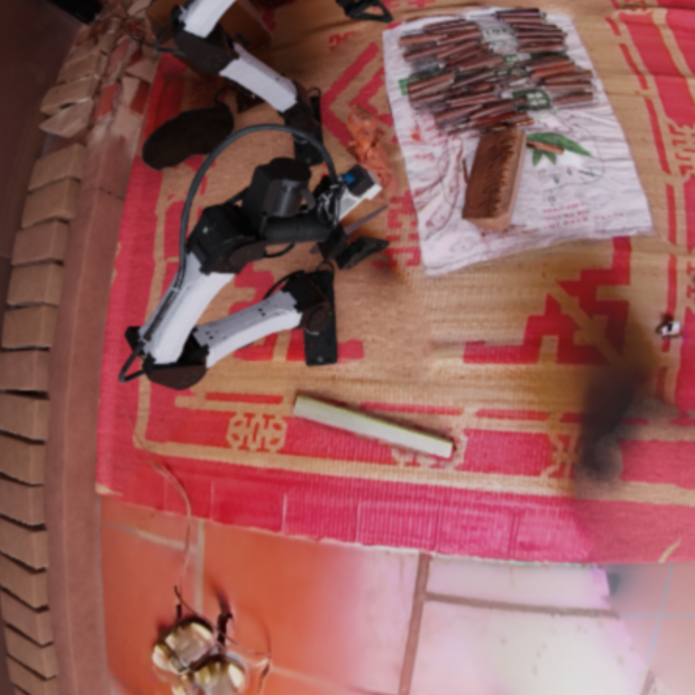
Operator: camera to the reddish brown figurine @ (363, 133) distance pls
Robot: 77.6 centimeters
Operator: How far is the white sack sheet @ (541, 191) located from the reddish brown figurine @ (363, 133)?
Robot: 38.2 centimeters
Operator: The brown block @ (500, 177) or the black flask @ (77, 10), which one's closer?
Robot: the brown block
